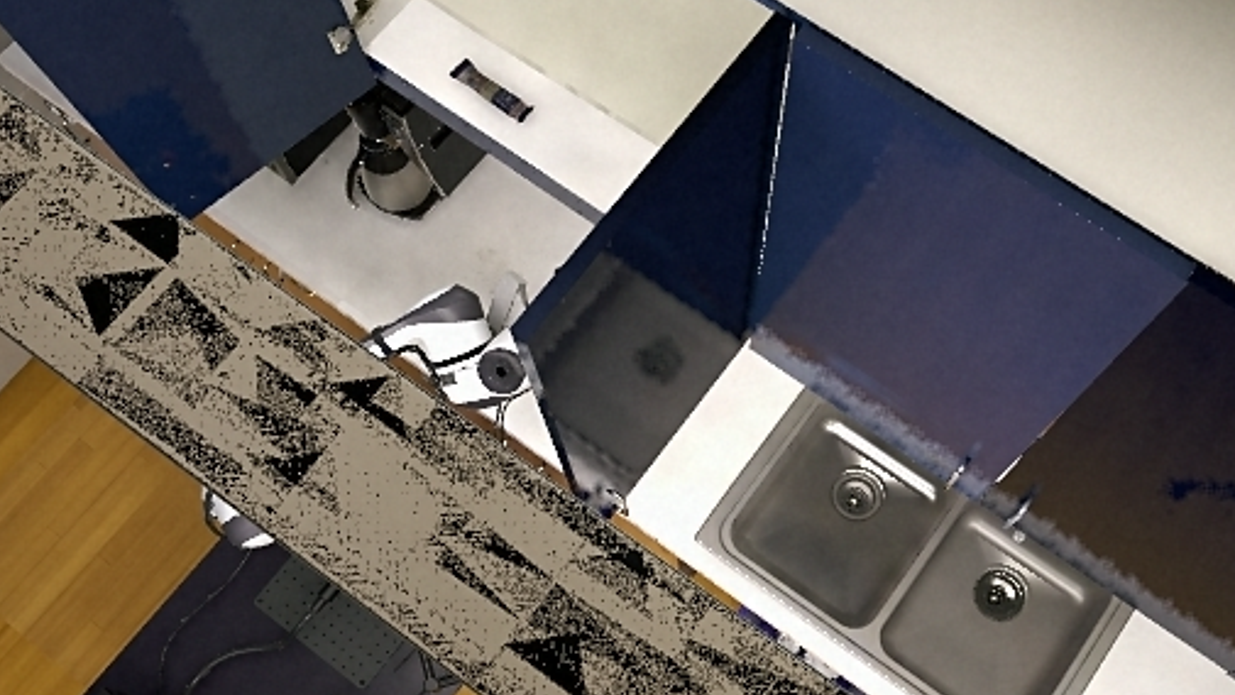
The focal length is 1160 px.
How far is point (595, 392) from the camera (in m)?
1.36
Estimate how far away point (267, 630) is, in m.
2.39
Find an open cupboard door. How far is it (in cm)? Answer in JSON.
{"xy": [250, 40], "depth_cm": 180.4}
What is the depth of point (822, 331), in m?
1.71
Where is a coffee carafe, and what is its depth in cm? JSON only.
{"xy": [385, 187], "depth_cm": 255.4}
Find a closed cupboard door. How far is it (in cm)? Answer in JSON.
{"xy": [1023, 307], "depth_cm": 130.5}
